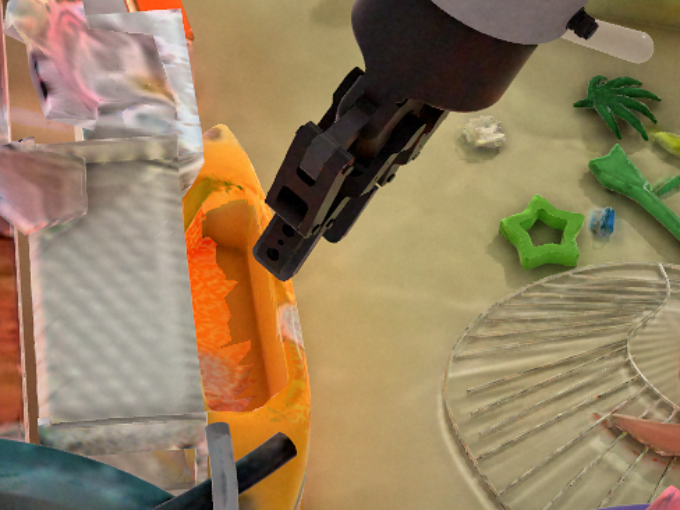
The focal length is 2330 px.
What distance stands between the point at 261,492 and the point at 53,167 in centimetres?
18.9

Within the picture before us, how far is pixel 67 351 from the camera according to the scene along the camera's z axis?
109.5cm

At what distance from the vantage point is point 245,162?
124.6cm

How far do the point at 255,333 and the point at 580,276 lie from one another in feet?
0.607

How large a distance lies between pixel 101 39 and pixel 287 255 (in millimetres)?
229

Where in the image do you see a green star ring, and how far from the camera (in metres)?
(572,223), 1.298 metres

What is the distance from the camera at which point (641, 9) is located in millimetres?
1403

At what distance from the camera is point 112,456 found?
1.143 meters

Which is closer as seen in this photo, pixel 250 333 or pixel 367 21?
pixel 367 21

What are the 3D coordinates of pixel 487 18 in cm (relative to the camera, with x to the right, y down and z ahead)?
(5.9, -9.4, 93.1)

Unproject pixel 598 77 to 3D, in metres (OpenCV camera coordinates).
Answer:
(0.152, -0.104, 1.368)

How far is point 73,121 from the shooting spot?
1.168 metres

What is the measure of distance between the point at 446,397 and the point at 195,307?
144 millimetres

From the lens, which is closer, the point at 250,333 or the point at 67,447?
the point at 67,447

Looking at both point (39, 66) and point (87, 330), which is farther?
point (39, 66)

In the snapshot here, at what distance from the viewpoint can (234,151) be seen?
1.252m

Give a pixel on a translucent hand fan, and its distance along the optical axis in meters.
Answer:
(638, 374), 1.248 meters

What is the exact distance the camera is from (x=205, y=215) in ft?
4.140

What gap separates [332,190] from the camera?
0.977 m
